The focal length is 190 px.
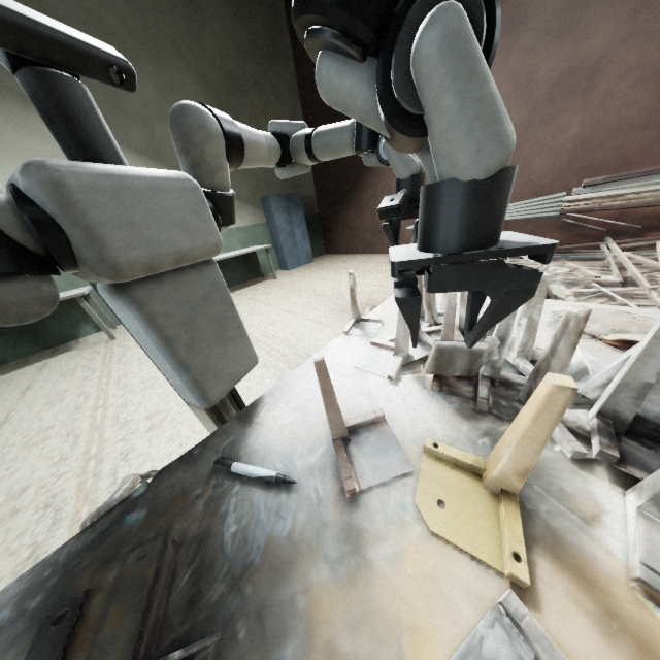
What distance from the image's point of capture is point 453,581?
21.6 centimetres

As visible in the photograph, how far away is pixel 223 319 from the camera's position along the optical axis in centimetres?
41.3

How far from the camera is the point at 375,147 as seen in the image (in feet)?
1.24

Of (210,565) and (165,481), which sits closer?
(210,565)

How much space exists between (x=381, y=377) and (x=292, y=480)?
284 mm

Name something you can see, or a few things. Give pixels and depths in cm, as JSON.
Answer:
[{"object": "yellow bracket", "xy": [500, 543], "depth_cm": 23.0}]

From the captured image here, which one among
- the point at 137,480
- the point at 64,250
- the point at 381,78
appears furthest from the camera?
the point at 137,480

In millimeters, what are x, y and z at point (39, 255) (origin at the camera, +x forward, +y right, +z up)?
(221, -330, 85)

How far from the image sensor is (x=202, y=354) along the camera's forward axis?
38.0 centimetres

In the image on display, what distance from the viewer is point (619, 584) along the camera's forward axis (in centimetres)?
19.9

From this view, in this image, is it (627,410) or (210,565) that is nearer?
(210,565)

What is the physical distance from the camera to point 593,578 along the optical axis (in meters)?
0.20

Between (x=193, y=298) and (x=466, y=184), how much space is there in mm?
410

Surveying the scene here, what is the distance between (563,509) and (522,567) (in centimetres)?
10.6

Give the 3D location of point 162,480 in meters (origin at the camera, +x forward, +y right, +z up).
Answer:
(0.361, -0.311, -0.278)

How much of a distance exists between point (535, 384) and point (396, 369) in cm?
23.9

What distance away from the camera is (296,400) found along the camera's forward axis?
0.47m

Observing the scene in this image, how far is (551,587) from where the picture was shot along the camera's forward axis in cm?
20.3
